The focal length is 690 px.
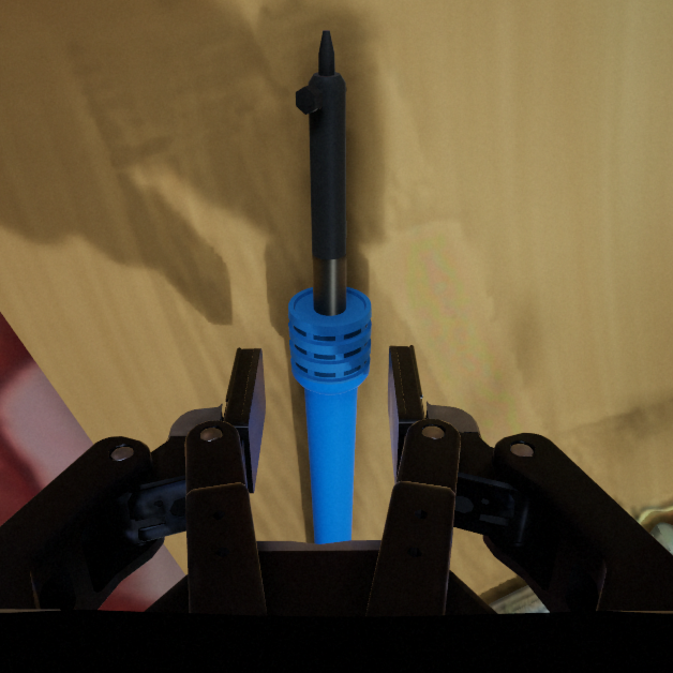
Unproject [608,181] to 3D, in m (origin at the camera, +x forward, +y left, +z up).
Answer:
(0.192, -0.076, 0.043)

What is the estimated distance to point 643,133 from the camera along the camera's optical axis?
185 millimetres

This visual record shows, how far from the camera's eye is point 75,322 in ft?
0.705

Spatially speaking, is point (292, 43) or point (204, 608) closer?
point (204, 608)

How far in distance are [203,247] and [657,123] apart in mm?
130

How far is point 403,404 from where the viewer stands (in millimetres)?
165

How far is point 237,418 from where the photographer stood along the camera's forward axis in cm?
16.2

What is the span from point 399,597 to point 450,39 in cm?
13.5

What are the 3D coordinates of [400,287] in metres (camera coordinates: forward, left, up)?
(0.208, -0.019, 0.015)

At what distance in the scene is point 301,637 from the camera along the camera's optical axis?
0.70 inches

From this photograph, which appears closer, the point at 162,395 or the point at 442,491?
the point at 442,491

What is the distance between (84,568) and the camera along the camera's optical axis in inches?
5.35

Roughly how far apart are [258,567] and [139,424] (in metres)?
0.131

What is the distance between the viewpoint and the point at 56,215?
0.198 meters

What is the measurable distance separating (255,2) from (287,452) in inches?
5.56

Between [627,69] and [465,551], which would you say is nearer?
[627,69]

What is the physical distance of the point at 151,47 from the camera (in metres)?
0.176

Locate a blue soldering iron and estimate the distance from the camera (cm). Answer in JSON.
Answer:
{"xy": [322, 371], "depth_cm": 19.5}
